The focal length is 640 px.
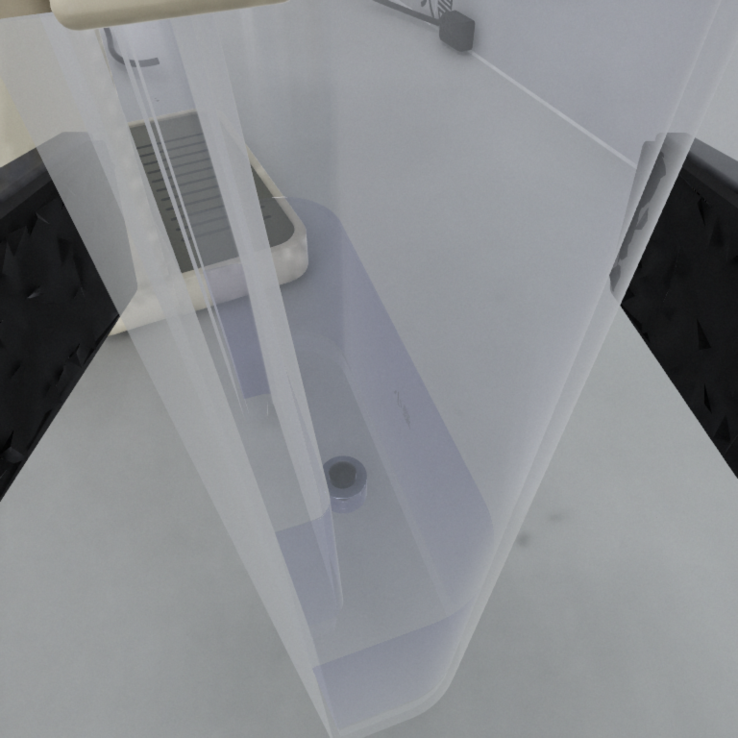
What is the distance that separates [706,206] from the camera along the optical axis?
0.227 feet

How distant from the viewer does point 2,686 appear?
25.5 cm

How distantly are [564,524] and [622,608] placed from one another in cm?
4.4

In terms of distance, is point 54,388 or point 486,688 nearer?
point 54,388

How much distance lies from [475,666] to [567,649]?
0.132 feet

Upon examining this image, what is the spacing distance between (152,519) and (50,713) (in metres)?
0.09

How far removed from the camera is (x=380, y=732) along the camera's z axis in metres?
0.25

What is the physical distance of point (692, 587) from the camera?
0.29 metres

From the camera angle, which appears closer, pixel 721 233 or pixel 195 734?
pixel 721 233

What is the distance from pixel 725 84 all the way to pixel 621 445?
0.27 metres

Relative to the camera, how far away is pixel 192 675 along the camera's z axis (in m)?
0.26

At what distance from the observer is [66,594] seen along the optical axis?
280 mm

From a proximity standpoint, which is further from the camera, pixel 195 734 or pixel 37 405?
pixel 195 734

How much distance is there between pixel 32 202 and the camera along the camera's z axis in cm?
6.7

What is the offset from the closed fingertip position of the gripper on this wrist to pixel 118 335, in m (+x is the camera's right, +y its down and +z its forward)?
(-0.150, 0.002, 0.291)

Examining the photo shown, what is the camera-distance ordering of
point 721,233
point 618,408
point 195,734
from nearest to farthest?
point 721,233
point 195,734
point 618,408

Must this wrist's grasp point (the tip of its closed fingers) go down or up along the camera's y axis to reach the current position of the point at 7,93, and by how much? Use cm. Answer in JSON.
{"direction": "up", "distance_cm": 9.6}

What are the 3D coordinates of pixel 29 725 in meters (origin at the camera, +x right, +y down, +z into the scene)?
(-0.131, 0.137, 0.246)

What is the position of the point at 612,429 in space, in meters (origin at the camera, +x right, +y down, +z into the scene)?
(0.131, 0.032, 0.343)

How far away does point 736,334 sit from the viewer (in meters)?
0.06

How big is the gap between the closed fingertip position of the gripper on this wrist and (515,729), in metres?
0.23

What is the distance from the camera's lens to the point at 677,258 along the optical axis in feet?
0.24

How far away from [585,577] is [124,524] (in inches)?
8.45

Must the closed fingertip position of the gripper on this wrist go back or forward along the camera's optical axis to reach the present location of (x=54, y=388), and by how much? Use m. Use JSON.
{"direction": "back", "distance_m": 0.022}

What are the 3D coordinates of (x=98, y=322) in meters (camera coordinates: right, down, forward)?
(-0.035, -0.006, 0.082)

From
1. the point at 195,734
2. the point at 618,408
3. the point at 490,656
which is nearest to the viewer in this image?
the point at 195,734

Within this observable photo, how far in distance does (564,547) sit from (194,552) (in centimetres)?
17.1
